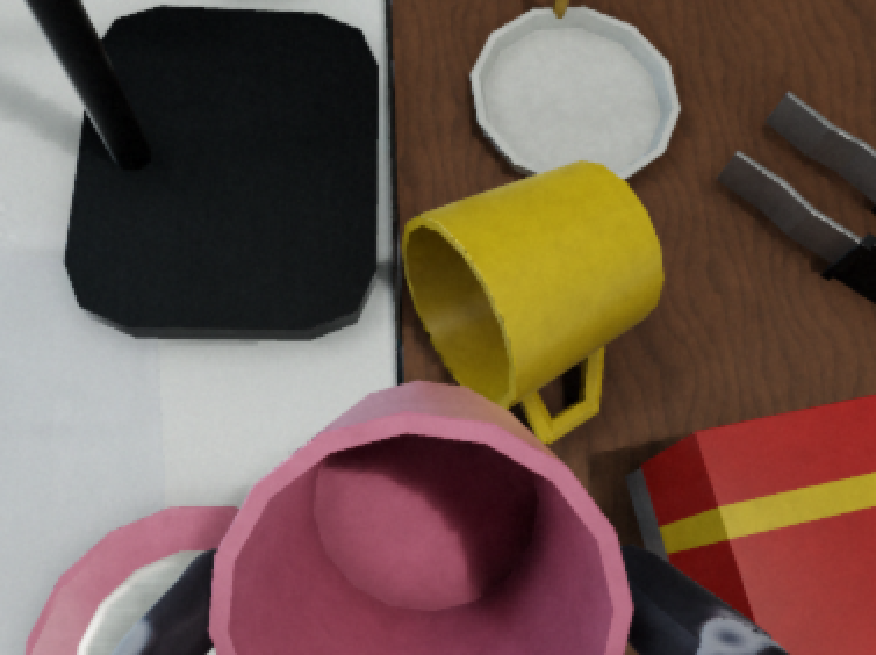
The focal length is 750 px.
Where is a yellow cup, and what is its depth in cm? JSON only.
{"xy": [570, 247], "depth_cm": 20.3}
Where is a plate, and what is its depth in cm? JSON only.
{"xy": [549, 117], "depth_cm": 27.8}
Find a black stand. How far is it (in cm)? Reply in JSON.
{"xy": [177, 138], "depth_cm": 25.6}
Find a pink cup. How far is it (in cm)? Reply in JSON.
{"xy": [433, 535], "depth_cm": 16.4}
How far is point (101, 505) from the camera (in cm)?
23.2
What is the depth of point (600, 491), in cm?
24.4
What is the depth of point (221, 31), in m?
0.269
